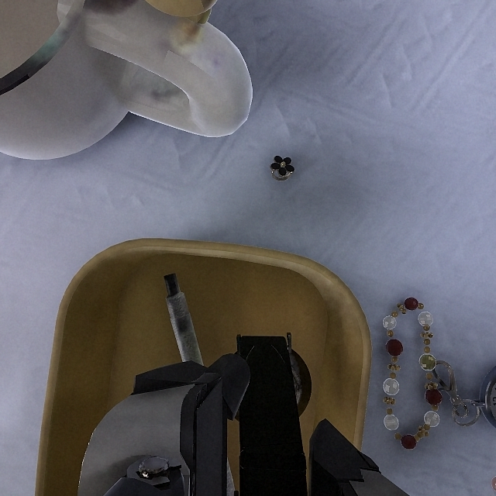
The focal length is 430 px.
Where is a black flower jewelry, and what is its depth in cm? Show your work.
Location: (283, 173)
Endpoints: (270, 168), (294, 168)
Size in pixels = 294 - 270 = 24 px
Physical size ≈ 1.2 cm
Distance from the camera = focal length · physical size / size in pixels = 430 · 1.2 / 24 = 21.5 cm
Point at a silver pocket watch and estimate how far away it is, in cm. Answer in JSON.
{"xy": [489, 388], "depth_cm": 21.3}
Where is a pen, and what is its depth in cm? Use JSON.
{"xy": [188, 346], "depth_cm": 20.4}
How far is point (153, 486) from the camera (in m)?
0.065
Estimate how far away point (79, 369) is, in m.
0.182
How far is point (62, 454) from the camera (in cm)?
17.8
